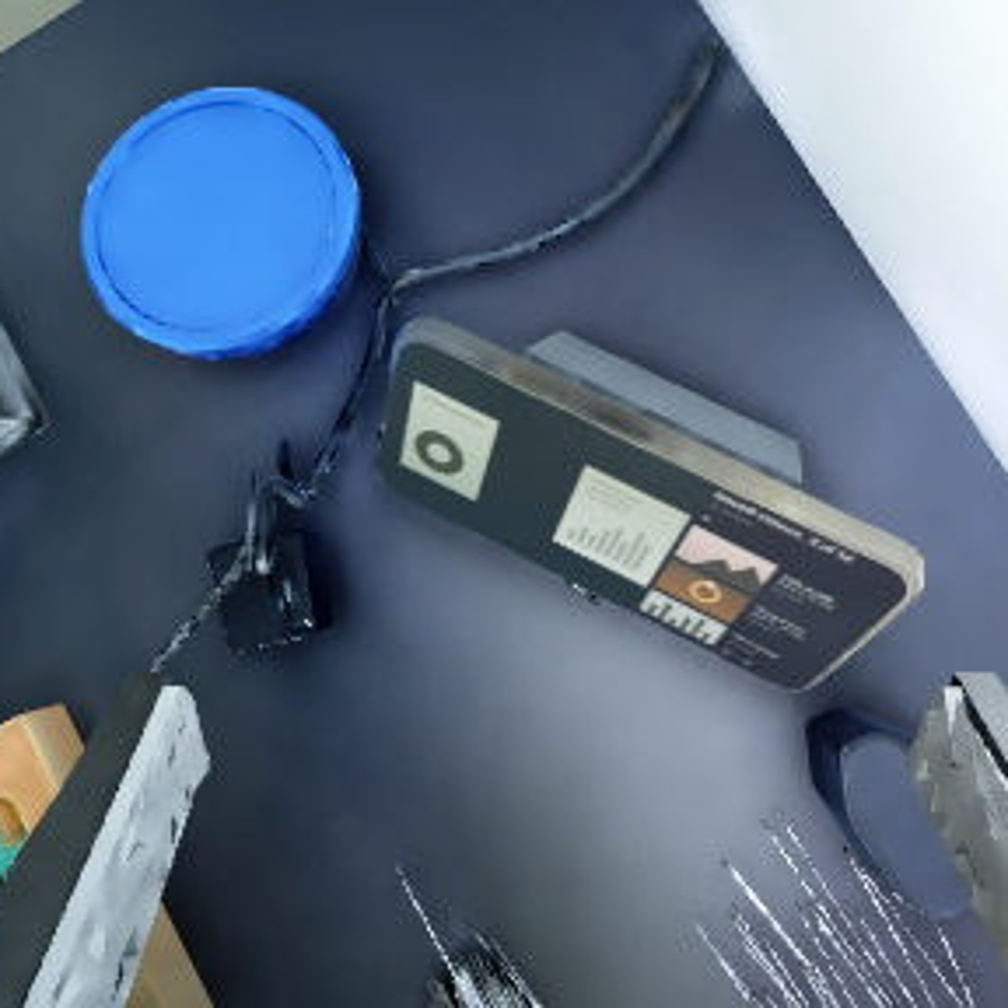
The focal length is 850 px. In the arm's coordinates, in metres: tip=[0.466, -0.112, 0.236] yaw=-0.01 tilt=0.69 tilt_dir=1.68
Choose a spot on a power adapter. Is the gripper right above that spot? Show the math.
Power adapter: at (295, 579)
Going straight down, the gripper lands at: (580, 617)
Offset right in the image: about -0.095 m
Offset up in the image: about 0.013 m
Image right, in the arm's axes = (cos(yaw), sin(yaw)) = (cos(-0.01), sin(-0.01)) = (1.000, -0.010)
Image up, in the arm's axes = (-sin(yaw), cos(yaw)) = (0.010, 1.000)
Move = offset right * image right + offset up * image up = -0.095 * (1.000, -0.010) + 0.013 * (0.010, 1.000) = (-0.095, 0.014) m
Goal = tip + move = (0.466, -0.112) + (-0.095, 0.014) = (0.371, -0.098) m
Length of the move = sqrt((-0.095)^2 + 0.014^2) = 0.096 m
Lined up (within 0.02 m)? 0.096 >= 0.02, so no
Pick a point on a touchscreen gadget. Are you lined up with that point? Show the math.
Touchscreen gadget: at (565, 474)
Going straight down, the gripper lands at: (580, 617)
Offset right in the image: about -0.003 m
Offset up in the image: about 0.045 m
Image right, in the arm's axes = (cos(yaw), sin(yaw)) = (cos(-0.01), sin(-0.01)) = (1.000, -0.010)
Image up, in the arm's axes = (-sin(yaw), cos(yaw)) = (0.010, 1.000)
Move = offset right * image right + offset up * image up = -0.003 * (1.000, -0.010) + 0.045 * (0.010, 1.000) = (-0.003, 0.045) m
Goal = tip + move = (0.466, -0.112) + (-0.003, 0.045) = (0.463, -0.067) m
Length of the move = sqrt((-0.003)^2 + 0.045^2) = 0.045 m
Lined up (within 0.02 m)? 0.045 >= 0.02, so no
